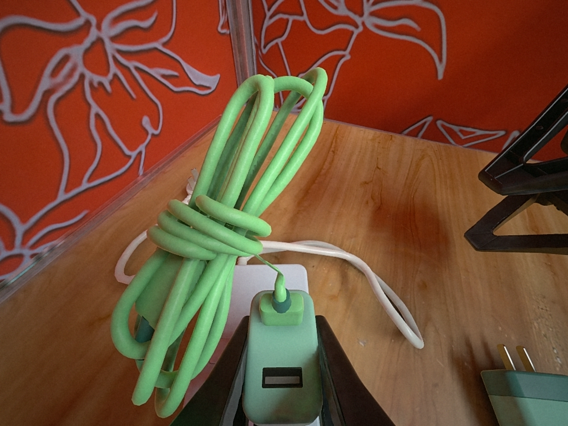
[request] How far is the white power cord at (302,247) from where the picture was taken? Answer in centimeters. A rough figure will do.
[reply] 19 cm
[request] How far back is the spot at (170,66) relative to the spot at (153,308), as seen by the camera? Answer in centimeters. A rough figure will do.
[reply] 27 cm
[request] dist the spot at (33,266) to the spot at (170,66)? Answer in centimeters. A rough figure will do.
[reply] 30 cm
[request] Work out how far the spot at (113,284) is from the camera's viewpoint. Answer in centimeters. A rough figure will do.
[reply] 21 cm
